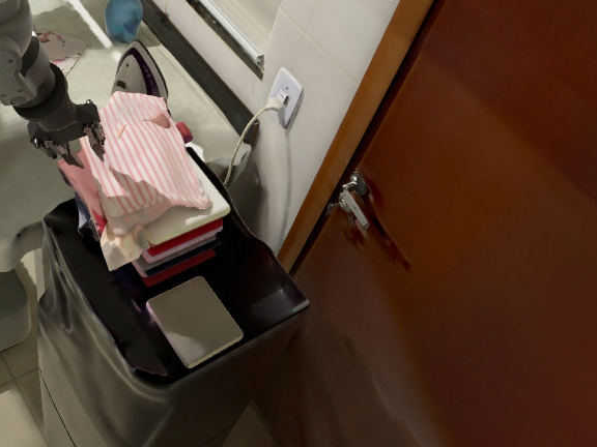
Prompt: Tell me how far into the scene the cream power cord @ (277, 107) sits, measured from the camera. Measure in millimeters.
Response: 1262

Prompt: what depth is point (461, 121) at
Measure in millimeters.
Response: 969

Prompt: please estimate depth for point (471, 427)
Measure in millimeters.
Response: 1215

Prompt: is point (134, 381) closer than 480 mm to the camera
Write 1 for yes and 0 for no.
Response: 0

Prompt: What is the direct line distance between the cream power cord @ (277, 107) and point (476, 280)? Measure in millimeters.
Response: 536

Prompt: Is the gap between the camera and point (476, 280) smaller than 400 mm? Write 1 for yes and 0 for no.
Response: 0

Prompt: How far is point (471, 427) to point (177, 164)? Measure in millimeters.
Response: 792

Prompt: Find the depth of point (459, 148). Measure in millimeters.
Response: 991

